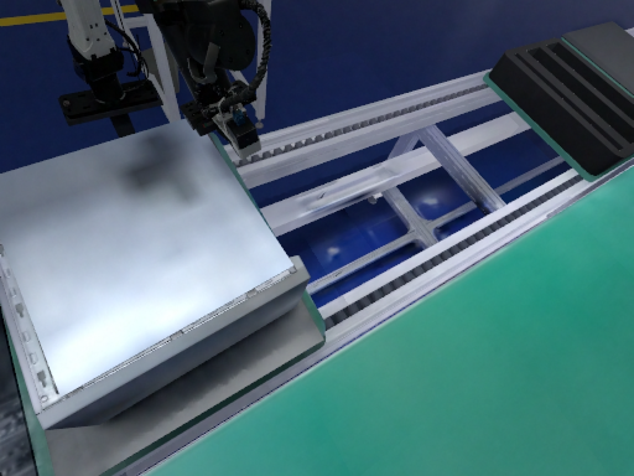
The silver computer case at column 188, row 356 from the grey case side panel at column 86, row 260, distance?
a: 0.197 metres b: 0.048 metres c: 0.098 metres d: 0.024 metres
a: 0.197 metres
Pixel column 77, row 260 from pixel column 60, row 158, distance?
a: 0.191 metres b: 1.179 metres c: 0.351 metres d: 0.643 metres
a: 0.191 metres
Pixel column 162, row 409 from pixel column 227, row 184, distance?
a: 0.088 metres b: 0.806 metres c: 0.184 metres d: 0.385 metres
d: 0.385 metres
Pixel column 115, row 66 from pixel column 53, row 456, distance?
a: 1.914 metres b: 1.167 metres c: 0.434 metres d: 0.712 metres
d: 0.712 metres
How much greater is the camera distance to pixel column 115, row 66 than to pixel column 162, row 409?
a: 0.152 metres b: 0.088 metres c: 0.051 metres d: 0.263 metres
a: 0.152 metres
Seen from the camera, which is farther off, pixel column 227, row 184 or the silver computer case at column 188, row 356?
a: pixel column 227, row 184 b: the silver computer case at column 188, row 356
a: pixel column 227, row 184
